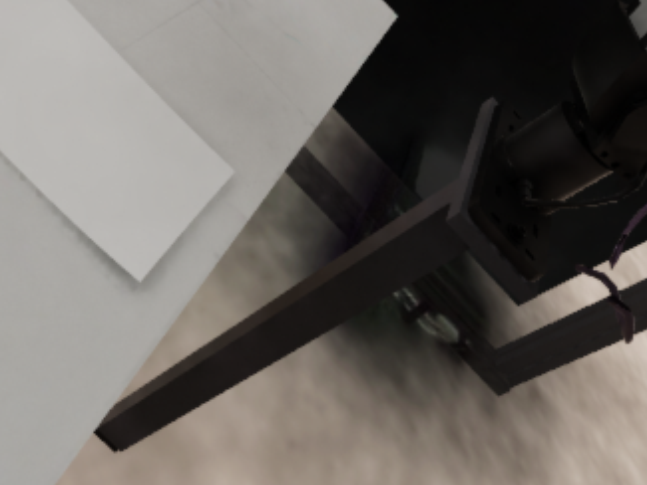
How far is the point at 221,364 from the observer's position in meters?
0.79

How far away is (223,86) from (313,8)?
16.8 cm

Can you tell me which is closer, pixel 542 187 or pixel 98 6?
pixel 98 6

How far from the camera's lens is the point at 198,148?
374 mm

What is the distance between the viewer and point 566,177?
561mm

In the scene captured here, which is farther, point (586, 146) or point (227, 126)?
point (586, 146)

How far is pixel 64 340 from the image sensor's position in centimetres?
27.0

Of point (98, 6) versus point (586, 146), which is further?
point (586, 146)

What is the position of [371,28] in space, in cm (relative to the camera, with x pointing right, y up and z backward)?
(3.9, 17.7, -61.4)

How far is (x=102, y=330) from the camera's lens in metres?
0.28

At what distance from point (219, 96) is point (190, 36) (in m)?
0.04

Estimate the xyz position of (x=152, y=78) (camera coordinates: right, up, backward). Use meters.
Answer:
(-0.089, 0.086, -0.379)

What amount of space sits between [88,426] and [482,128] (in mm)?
453

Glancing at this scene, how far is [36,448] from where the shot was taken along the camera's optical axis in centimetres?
24.4

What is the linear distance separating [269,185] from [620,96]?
25.0cm

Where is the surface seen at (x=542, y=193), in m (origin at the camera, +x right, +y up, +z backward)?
(0.160, 0.037, -0.573)

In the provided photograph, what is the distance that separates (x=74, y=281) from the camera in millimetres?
285

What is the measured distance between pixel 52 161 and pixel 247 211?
0.11 metres

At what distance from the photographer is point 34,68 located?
0.32 m

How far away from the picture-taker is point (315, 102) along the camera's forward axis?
48.8cm

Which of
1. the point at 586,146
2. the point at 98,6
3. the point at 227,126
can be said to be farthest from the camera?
the point at 586,146

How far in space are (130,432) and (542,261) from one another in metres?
0.56

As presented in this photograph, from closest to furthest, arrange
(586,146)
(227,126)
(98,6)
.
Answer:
(98,6), (227,126), (586,146)
